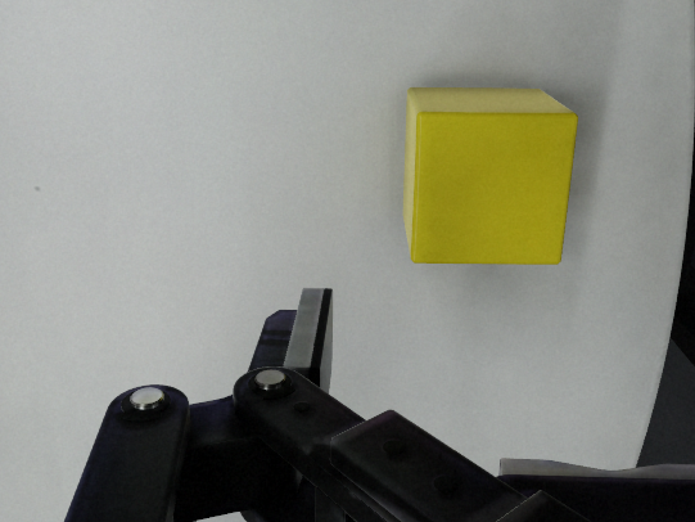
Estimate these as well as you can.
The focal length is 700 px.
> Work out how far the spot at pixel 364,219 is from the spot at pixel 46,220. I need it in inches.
5 in.
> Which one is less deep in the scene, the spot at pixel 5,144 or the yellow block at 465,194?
The yellow block at 465,194.
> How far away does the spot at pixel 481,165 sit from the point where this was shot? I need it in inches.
8 in.
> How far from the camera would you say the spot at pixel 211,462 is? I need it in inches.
4 in.
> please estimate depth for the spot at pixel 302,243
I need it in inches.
11 in.
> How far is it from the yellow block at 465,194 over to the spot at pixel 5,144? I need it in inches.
7 in.
